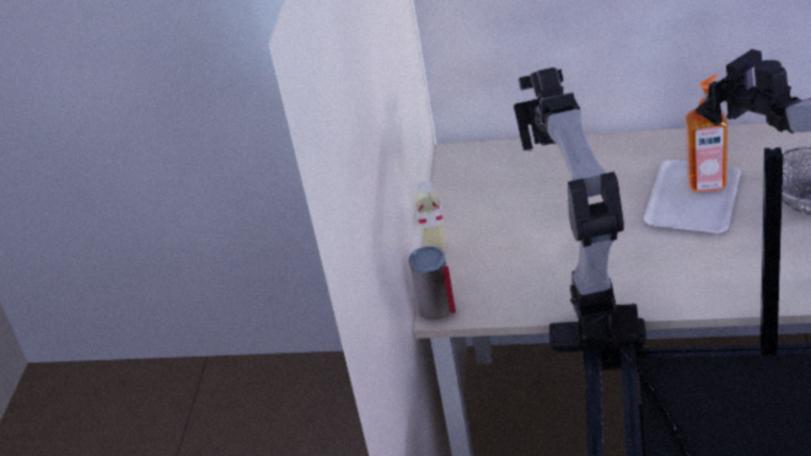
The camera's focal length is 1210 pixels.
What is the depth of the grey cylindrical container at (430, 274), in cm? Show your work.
Real span ≈ 16.7 cm
Edges: (425, 246), (439, 319)
Span in pixels = √((439 − 425)² + (319 − 246)²) = 74 px
Distance = focal length × real span / span in pixels = 1210 × 16.7 / 74 = 273.1 cm
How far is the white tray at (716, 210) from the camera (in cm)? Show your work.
Real span ≈ 19.0 cm
Edges: (652, 191), (733, 200)
Span in pixels = √((733 − 652)² + (200 − 191)²) = 81 px
Distance = focal length × real span / span in pixels = 1210 × 19.0 / 81 = 283.8 cm
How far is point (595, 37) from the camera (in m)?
2.988
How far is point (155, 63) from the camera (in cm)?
314.8
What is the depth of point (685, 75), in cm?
302.8
